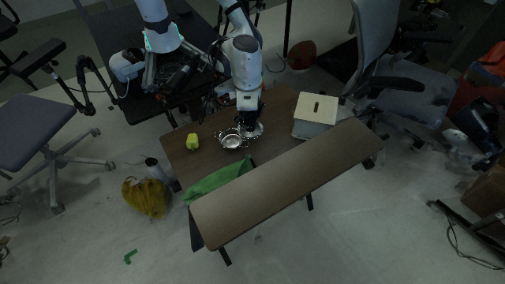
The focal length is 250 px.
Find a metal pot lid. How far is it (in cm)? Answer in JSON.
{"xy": [248, 135], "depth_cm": 92.6}
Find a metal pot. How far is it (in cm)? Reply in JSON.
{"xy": [231, 134], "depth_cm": 99.8}
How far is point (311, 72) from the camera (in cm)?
229.4
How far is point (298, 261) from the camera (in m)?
1.35
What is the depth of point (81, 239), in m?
1.46
